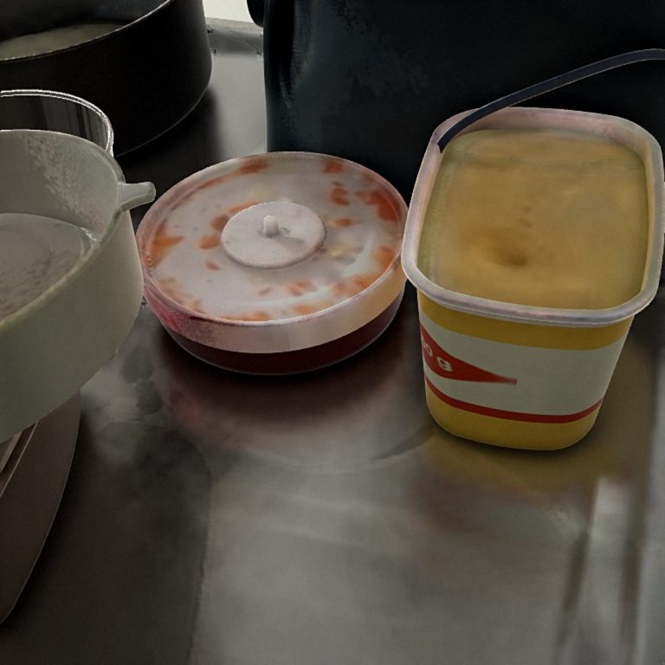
| distance the black power cord at pixel x=493, y=106 to the round lid at pixel x=338, y=281 | 9.3 cm |
| the yellow margarine tub at pixel x=513, y=263 or the round lid at pixel x=338, y=281 farther away | the round lid |
| the black power cord at pixel x=493, y=106 camera depth | 38.0 cm |
| the point at x=619, y=166 depth (from camera) | 39.0 cm |
| depth at the point at x=558, y=31 | 40.2 cm |
| farther item, the point at x=416, y=97 vs the point at x=291, y=537 | the point at x=416, y=97 |
| depth to the point at x=608, y=528 | 35.8 cm |
